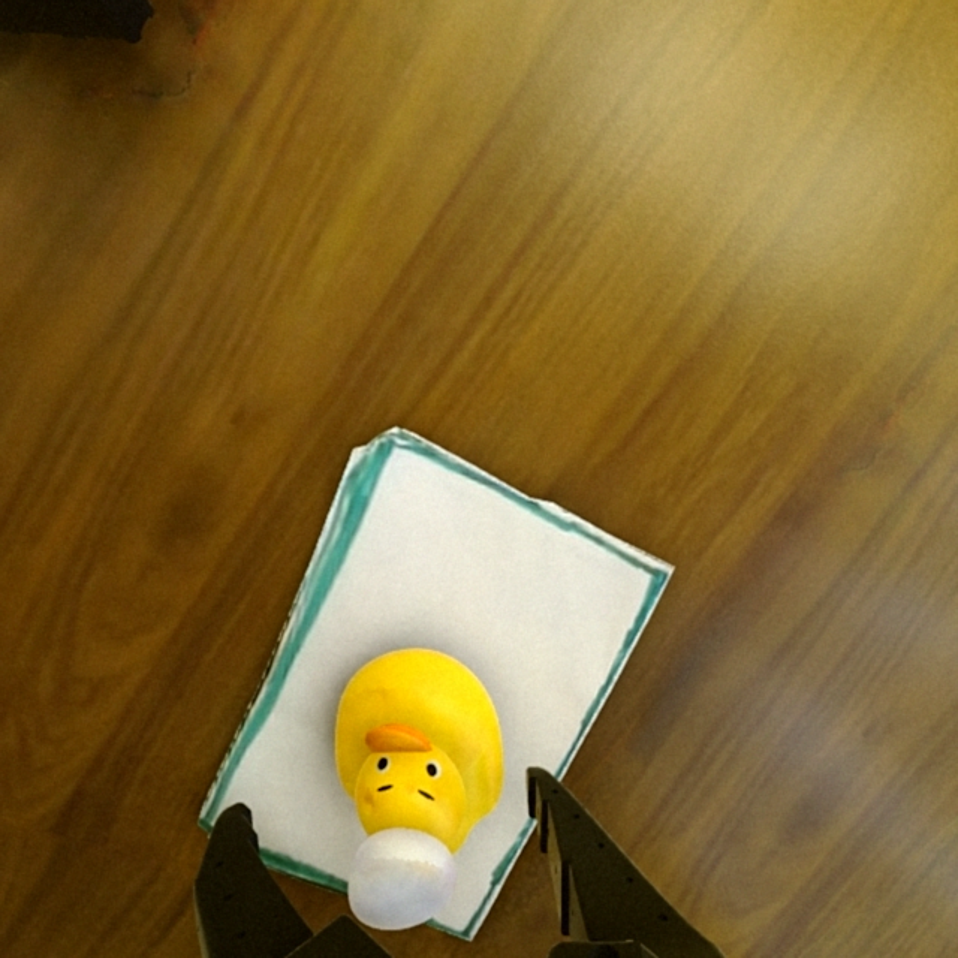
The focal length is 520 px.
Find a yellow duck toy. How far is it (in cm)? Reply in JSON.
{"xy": [397, 705], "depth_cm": 14.2}
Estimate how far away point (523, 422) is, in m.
0.16
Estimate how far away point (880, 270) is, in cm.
15.8
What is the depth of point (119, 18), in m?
0.12
